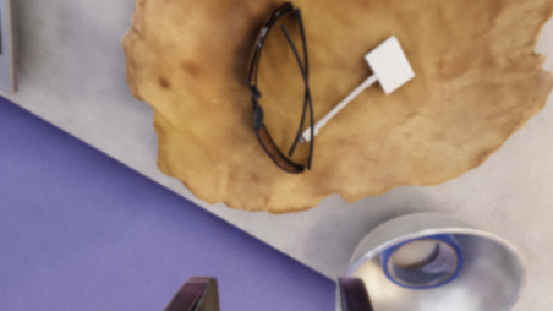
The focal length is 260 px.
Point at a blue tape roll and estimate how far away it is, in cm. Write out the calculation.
Position in the image: (450, 257)
Edge pixels: (383, 271), (462, 255)
Apparent span = √((462 − 383)² + (271 − 255)²) = 81 px
Physical span ≈ 9.4 cm
Distance from the camera = focal length × physical span / apparent span = 260 × 9.4 / 81 = 30.2 cm
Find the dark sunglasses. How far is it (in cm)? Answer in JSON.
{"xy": [267, 143], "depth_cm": 22.8}
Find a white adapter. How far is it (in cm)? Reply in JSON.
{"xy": [397, 64], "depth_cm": 21.2}
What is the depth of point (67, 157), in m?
0.279
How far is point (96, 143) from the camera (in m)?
0.272
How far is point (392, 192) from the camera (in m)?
0.302
